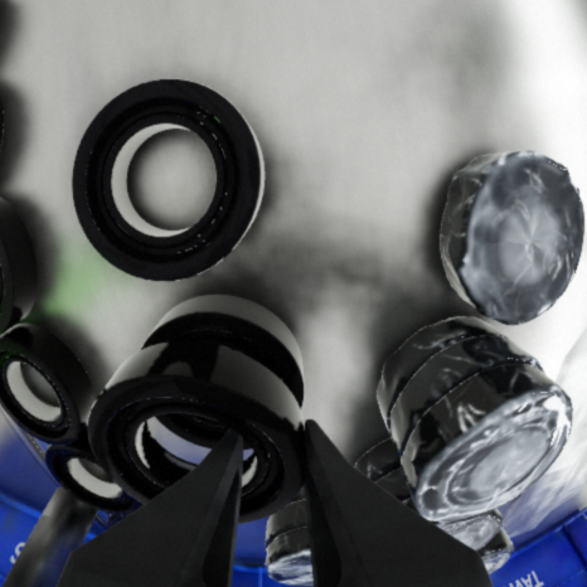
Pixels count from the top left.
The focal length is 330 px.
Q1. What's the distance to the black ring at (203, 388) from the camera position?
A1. About 0.078m.

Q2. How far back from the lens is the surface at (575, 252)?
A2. I'd estimate 0.111m.

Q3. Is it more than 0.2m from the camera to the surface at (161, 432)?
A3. Nope.

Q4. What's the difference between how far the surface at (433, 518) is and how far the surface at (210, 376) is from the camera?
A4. About 0.023m.

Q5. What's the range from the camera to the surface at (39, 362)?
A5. Depth: 0.124m.

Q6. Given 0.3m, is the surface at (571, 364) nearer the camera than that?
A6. Yep.

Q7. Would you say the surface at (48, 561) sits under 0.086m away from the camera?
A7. Nope.

